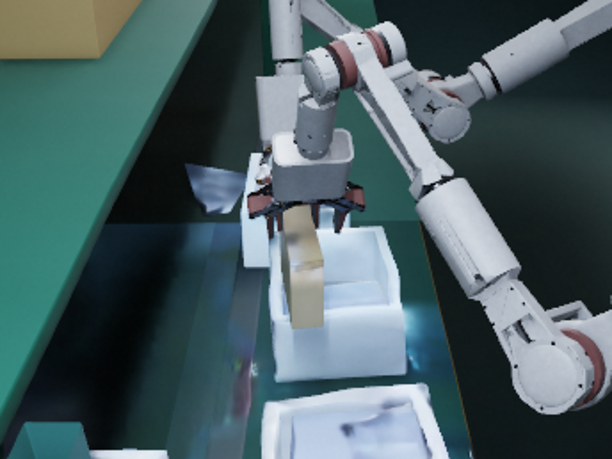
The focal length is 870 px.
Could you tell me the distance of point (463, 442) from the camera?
1163 millimetres

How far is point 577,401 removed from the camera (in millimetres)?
713

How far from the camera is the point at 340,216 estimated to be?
1.065 m

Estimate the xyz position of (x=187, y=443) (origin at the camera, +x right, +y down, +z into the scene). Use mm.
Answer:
(-158, 288, 1173)

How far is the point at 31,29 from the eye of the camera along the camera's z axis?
1.144 m

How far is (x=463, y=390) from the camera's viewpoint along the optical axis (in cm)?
242.6

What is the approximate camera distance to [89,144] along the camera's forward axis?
90.5cm

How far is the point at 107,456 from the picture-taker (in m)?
1.000

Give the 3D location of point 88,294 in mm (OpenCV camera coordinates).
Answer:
(-374, 112, 1507)

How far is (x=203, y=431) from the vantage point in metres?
1.194

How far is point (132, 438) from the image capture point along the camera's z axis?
3.887 ft

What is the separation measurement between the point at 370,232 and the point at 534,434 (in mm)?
1084

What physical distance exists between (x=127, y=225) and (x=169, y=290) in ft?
0.893

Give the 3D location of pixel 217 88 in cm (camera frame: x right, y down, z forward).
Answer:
(-24.5, -39.4, 243.9)

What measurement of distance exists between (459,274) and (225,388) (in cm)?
60.3
